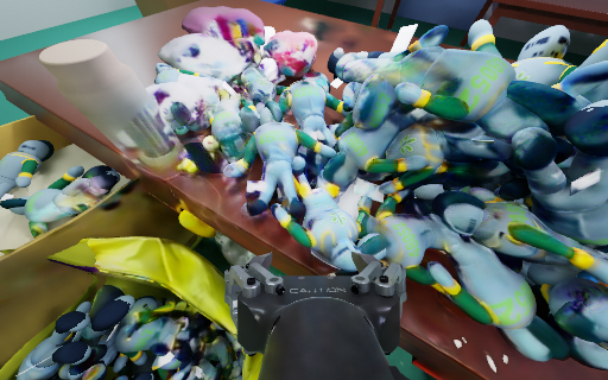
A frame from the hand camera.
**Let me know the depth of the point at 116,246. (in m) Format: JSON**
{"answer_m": 0.493}

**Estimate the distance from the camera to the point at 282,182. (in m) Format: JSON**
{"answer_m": 0.359}

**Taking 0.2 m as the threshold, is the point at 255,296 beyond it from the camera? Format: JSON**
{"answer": false}

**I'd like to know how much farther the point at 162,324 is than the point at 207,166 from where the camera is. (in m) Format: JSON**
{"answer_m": 0.105}

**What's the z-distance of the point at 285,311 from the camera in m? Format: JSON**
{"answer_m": 0.082}

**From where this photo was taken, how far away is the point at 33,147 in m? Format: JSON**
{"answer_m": 0.601}

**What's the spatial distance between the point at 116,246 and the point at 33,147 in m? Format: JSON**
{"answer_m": 0.481}

